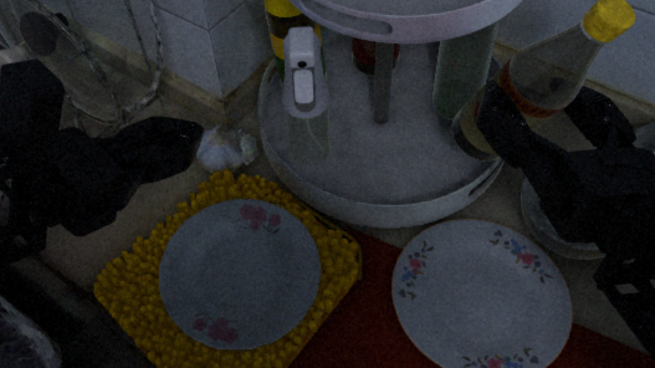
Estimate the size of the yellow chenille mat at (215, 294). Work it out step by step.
True size ≈ 23.0 cm
Opposite edges: (154, 364), (299, 201)
Apparent size = sqrt((299 - 154)^2 + (364 - 201)^2) = 218 px
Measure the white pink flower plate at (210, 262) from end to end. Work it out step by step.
True size ≈ 17.2 cm
Opposite edges: (159, 274), (320, 274)
Apparent size = 320 - 159 = 161 px
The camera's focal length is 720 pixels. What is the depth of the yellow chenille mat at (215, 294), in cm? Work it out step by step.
Distance = focal length * true size / apparent size = 720 * 23.0 / 218 = 76.0 cm
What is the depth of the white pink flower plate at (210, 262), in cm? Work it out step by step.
Distance = focal length * true size / apparent size = 720 * 17.2 / 161 = 76.9 cm
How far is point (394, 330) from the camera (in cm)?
72.2
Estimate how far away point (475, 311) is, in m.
0.72
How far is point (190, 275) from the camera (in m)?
0.78
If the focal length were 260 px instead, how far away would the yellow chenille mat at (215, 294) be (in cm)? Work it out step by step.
Distance = focal length * true size / apparent size = 260 * 23.0 / 218 = 27.4 cm
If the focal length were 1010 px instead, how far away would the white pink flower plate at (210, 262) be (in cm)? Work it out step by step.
Distance = focal length * true size / apparent size = 1010 * 17.2 / 161 = 107.9 cm
